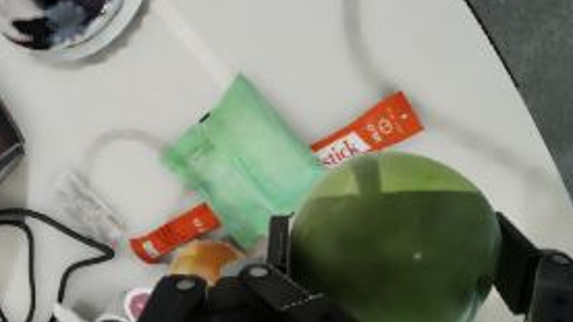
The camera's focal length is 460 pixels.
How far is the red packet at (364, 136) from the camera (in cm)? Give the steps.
Real span ~ 7.3 cm
Opposite edges: (322, 160), (412, 109)
Span in the image = sqrt((412 - 322)**2 + (160 - 109)**2) = 103 px
Distance = focal length * real span / span in the image = 460 * 7.3 / 103 = 32.6 cm
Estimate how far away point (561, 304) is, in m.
0.092
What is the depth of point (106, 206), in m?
0.363
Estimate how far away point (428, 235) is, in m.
0.120
